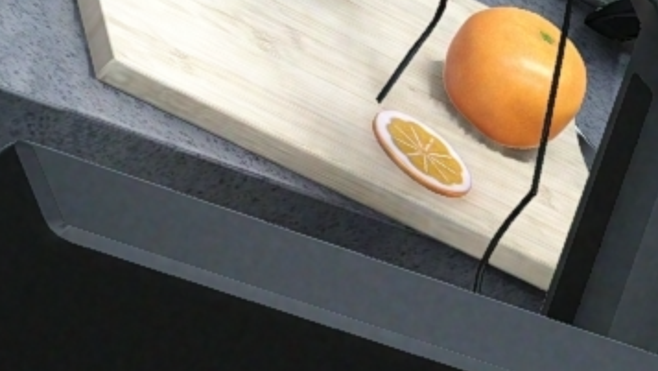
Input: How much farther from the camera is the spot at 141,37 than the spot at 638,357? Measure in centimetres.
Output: Approximately 107 centimetres
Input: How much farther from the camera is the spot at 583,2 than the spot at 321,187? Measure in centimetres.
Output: Approximately 37 centimetres
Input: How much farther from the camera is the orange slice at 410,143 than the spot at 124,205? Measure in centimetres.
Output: Approximately 126 centimetres
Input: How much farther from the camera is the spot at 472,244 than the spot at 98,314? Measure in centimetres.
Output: Approximately 126 centimetres
